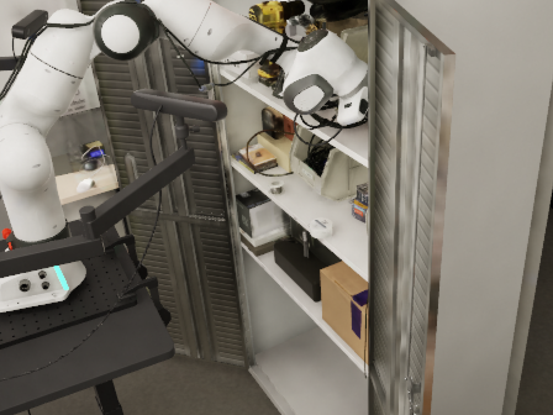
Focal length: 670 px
**From this vantage point, how far off is the small orange printed box seen at x=258, y=159?
(A) 445 cm (B) 215 cm**
B

**From this vantage point, how far off is the cabinet door seen at x=414, y=157?
(A) 109 cm (B) 23 cm (C) 50 cm (D) 11 cm**
A

**From this vantage point, how far off is pixel x=143, y=67?
(A) 413 cm (B) 211 cm**
B

**From this vantage point, how far off is pixel x=347, y=176?
(A) 439 cm (B) 193 cm (C) 291 cm (D) 661 cm**
B

**From this vantage point, how far off is pixel x=261, y=217?
(A) 129 cm (B) 229 cm**
B

**From this vantage point, how far off is pixel x=541, y=16?
(A) 139 cm (B) 277 cm**
A

